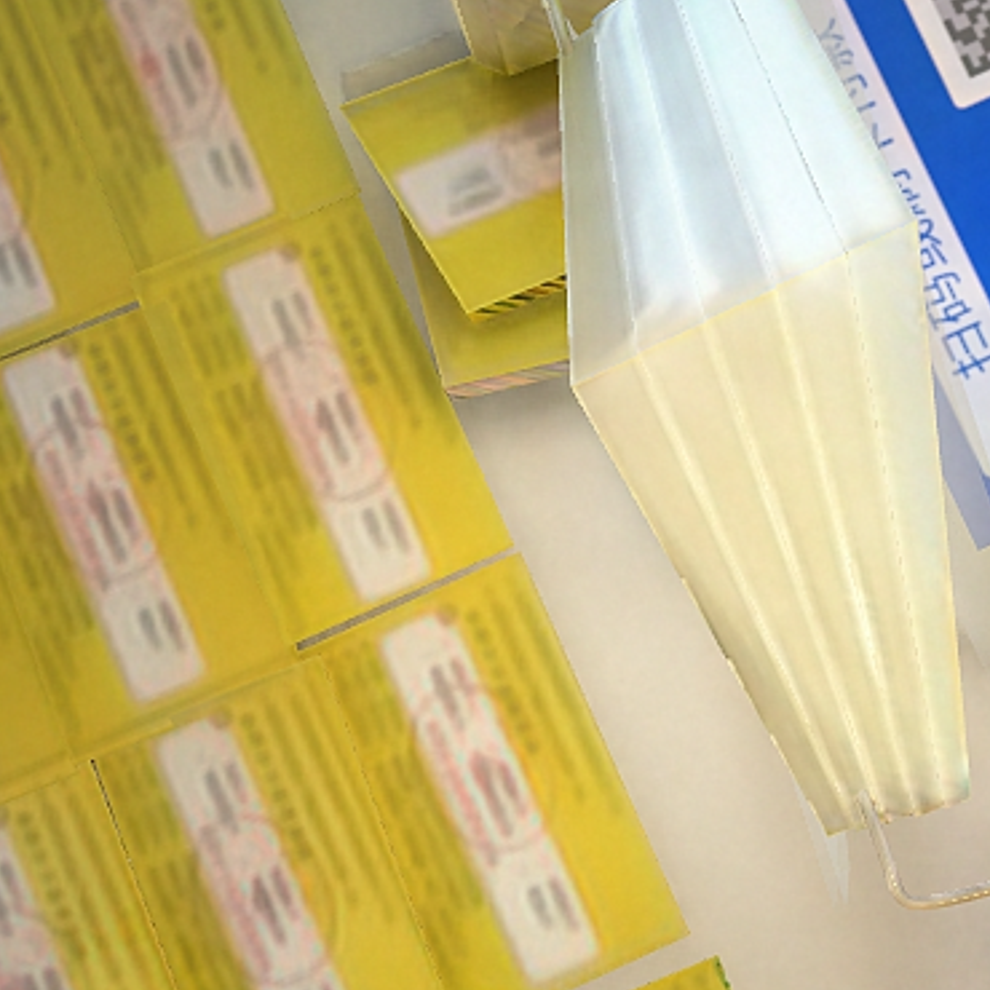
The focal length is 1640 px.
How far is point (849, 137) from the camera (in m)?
0.218
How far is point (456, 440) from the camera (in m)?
0.369
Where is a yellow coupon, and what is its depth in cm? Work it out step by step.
Position in the image: (111, 469)
Endpoints: (44, 345), (184, 705)
Size in the image = √((184 − 44)² + (705 − 345)²) = 386 px
Actual size ≈ 8.8 cm
Distance = focal length × actual size / size in the image = 1640 × 8.8 / 386 = 37.4 cm
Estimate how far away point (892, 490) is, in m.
0.226
